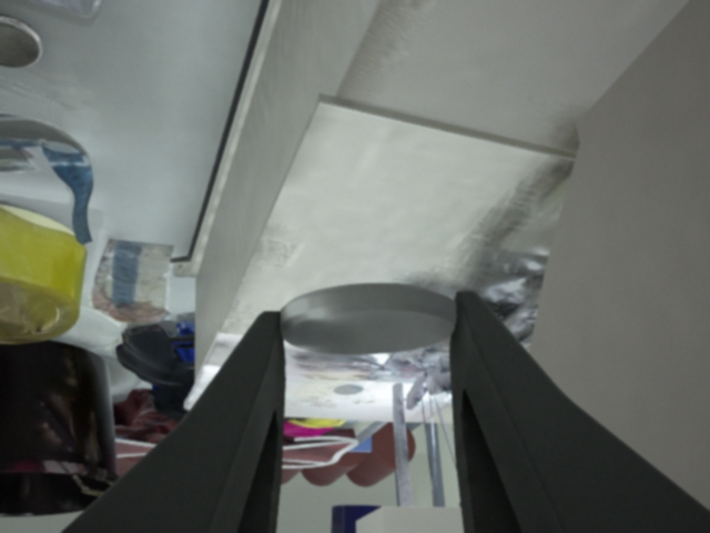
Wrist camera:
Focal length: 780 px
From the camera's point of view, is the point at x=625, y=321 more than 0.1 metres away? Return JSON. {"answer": true}
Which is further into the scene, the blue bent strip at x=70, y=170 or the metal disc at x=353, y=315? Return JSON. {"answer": "blue bent strip"}
